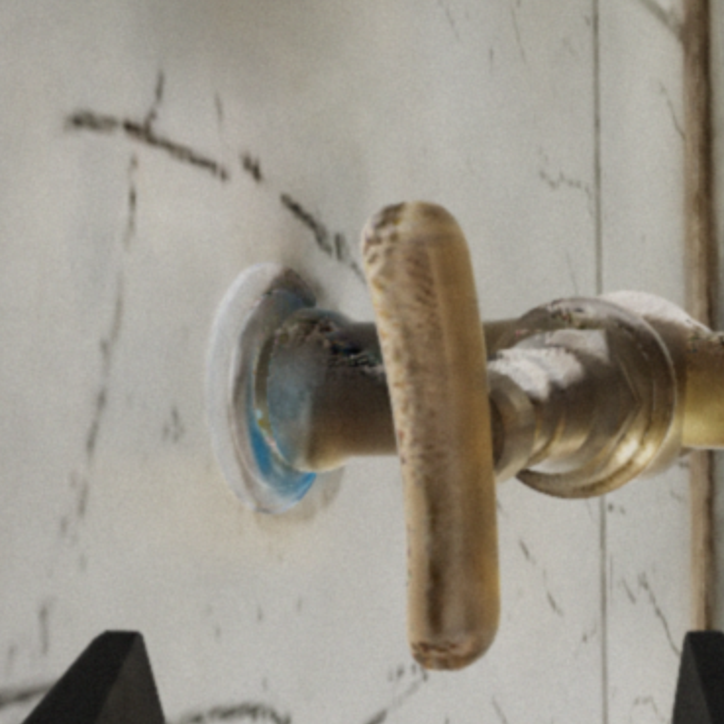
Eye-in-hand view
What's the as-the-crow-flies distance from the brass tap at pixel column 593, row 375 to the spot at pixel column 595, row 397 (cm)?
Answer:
0.3
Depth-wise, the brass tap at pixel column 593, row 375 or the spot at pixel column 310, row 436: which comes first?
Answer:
brass tap at pixel column 593, row 375
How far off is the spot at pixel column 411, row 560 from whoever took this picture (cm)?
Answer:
13.4
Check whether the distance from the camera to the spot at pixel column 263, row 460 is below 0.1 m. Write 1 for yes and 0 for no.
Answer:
0
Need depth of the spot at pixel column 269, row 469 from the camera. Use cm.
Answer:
21.5
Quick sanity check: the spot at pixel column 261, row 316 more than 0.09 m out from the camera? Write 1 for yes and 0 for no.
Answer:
1
